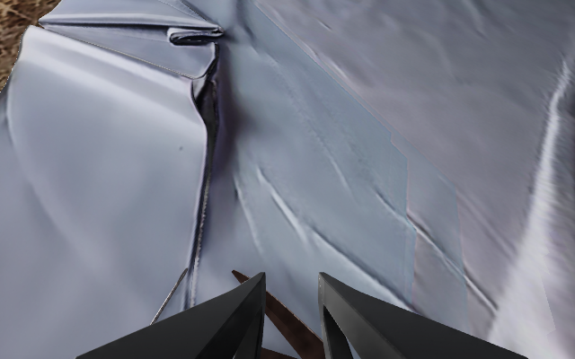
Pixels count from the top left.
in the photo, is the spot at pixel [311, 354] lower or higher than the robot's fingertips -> lower
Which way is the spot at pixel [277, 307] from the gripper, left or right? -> left
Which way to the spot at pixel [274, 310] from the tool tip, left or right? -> left
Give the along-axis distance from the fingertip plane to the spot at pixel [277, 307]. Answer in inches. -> around 3 inches
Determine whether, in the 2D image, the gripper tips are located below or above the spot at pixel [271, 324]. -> above
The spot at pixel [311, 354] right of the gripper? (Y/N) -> Y
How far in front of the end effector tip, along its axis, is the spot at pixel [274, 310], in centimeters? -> around 7 centimeters
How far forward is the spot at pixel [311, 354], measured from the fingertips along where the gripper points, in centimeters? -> around 6 centimeters
